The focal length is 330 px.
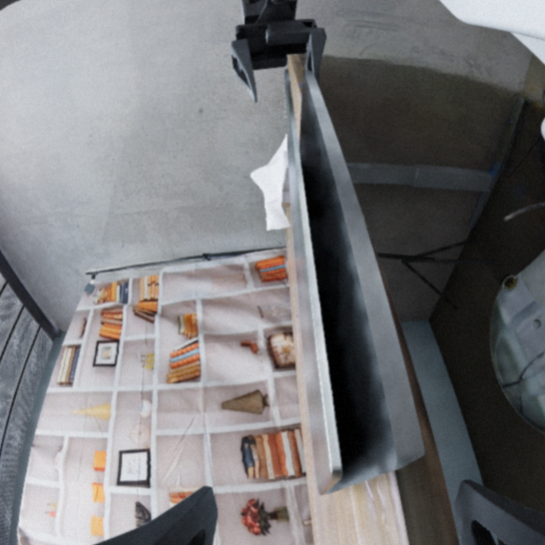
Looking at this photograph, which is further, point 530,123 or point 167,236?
point 167,236

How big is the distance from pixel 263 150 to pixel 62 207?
3.060 feet

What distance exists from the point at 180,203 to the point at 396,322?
122.8cm

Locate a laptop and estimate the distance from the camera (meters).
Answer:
[347,403], 0.151 meters

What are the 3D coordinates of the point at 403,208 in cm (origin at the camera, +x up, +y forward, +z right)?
(27.0, 128.3, 54.0)

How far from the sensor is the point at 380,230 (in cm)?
137.0

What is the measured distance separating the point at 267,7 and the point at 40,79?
1089mm

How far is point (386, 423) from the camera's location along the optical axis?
9.1 centimetres

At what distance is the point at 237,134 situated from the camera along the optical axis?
3.537 ft

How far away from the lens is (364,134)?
1.062m

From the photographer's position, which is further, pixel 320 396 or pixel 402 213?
pixel 402 213

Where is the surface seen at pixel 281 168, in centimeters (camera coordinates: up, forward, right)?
(20.6, 63.4, 1.6)

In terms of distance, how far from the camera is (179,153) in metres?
1.127

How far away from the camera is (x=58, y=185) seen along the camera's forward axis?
3.910ft

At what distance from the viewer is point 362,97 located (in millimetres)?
965

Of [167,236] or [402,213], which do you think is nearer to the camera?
[402,213]

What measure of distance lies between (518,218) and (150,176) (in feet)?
4.655

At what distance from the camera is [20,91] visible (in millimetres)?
881
